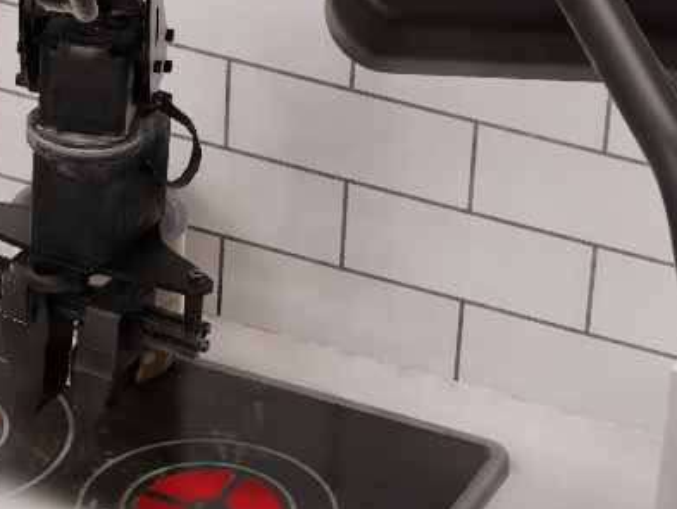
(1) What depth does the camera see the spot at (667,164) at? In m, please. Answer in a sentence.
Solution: The depth is 0.71 m.
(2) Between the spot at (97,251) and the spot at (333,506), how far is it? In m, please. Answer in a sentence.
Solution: The distance is about 0.13 m.
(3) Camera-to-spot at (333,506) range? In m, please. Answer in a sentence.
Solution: The depth is 1.25 m.
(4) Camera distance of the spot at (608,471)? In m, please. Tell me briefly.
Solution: 1.29 m from the camera.
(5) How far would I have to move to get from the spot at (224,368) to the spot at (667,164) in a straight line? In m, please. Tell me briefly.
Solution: 0.63 m
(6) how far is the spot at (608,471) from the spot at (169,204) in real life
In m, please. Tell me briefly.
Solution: Best guess: 0.19 m.
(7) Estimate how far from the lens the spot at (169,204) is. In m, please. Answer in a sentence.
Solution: It's 1.32 m away.
